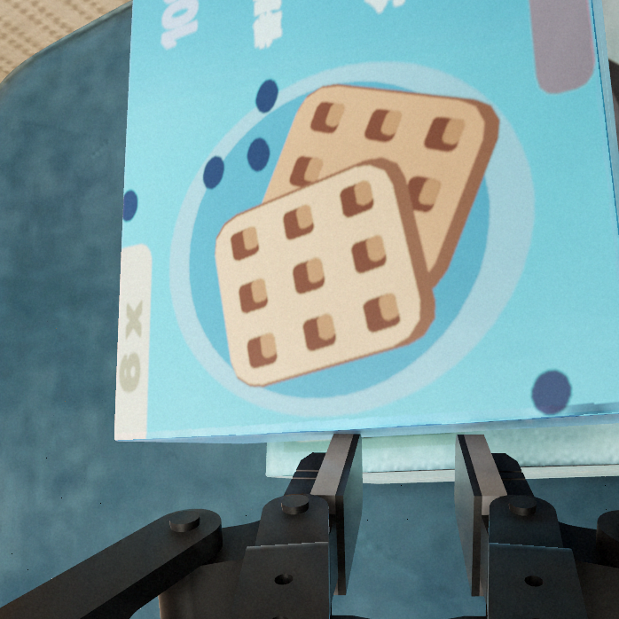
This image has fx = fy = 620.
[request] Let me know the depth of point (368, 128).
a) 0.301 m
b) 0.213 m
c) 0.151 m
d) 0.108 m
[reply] c) 0.151 m
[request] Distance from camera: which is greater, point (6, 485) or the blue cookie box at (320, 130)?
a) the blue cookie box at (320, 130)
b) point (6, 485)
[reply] b) point (6, 485)
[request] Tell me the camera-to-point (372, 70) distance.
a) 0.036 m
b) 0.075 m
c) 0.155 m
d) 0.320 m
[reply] c) 0.155 m
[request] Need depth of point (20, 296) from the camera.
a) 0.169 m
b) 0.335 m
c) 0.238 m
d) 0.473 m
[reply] d) 0.473 m
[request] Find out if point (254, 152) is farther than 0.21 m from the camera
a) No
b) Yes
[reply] a) No
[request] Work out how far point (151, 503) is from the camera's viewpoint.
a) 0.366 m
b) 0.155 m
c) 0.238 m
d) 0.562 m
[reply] a) 0.366 m
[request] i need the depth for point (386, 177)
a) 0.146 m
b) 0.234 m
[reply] a) 0.146 m
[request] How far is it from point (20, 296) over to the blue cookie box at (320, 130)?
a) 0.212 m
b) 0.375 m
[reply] b) 0.375 m
